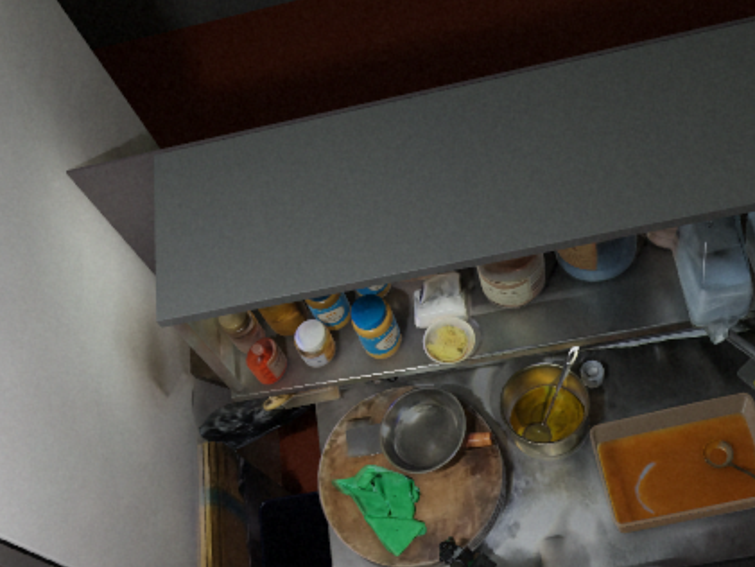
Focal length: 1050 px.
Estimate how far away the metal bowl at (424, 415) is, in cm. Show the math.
True size ≈ 20.7 cm
Edges: (390, 462), (455, 397)
Apparent size = √((455 − 390)² + (462 − 397)²) = 92 px
Distance from the camera = focal length × true size / apparent size = 1050 × 20.7 / 92 = 236.2 cm
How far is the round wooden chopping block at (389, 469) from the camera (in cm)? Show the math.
True size ≈ 43.4 cm
Edges: (333, 430), (485, 537)
Apparent size = √((485 − 333)² + (537 − 430)²) = 186 px
Distance from the camera = focal length × true size / apparent size = 1050 × 43.4 / 186 = 245.0 cm
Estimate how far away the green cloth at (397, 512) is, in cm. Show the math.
True size ≈ 20.7 cm
Edges: (361, 468), (418, 536)
Apparent size = √((418 − 361)² + (536 − 468)²) = 89 px
Distance from the camera = focal length × true size / apparent size = 1050 × 20.7 / 89 = 244.2 cm
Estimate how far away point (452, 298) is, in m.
2.267
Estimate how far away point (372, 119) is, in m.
2.051
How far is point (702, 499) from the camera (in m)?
2.305
